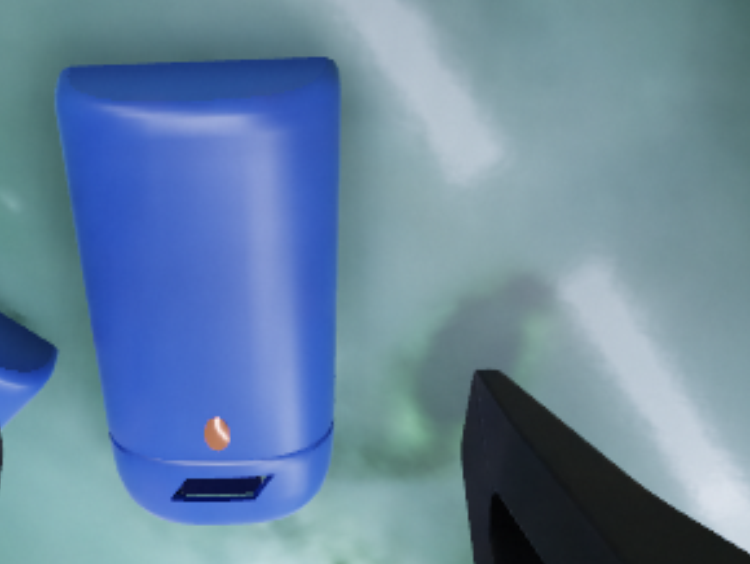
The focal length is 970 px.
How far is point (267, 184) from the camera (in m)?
0.139
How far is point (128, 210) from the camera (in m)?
0.142
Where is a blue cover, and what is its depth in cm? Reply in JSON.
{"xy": [218, 407], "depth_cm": 16.4}
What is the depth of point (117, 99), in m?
0.134
